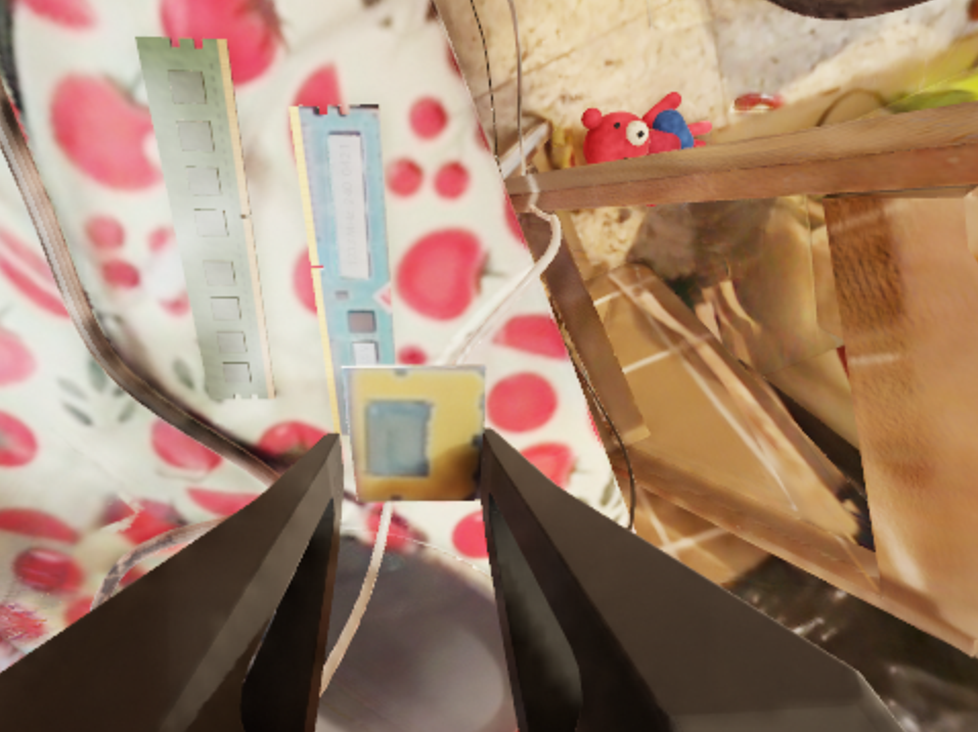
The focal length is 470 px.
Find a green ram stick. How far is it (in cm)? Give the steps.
Pixel: (211, 240)
Opposite edges: (180, 37), (252, 394)
Apparent size = sqrt((252 - 180)^2 + (394 - 37)^2) = 364 px
Physical size ≈ 12.8 cm
Distance = focal length * physical size / apparent size = 470 * 12.8 / 364 = 16.5 cm
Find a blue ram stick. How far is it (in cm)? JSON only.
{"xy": [346, 142], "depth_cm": 15.6}
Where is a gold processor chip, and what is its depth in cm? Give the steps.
Pixel: (408, 459)
Opposite edges: (349, 434), (484, 432)
Apparent size = sqrt((484 - 349)^2 + (434 - 432)^2) = 135 px
Physical size ≈ 3.0 cm
Distance = focal length * physical size / apparent size = 470 * 3.0 / 135 = 10.4 cm
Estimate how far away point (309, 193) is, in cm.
16.4
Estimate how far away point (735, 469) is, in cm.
63.7
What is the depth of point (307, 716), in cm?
7.8
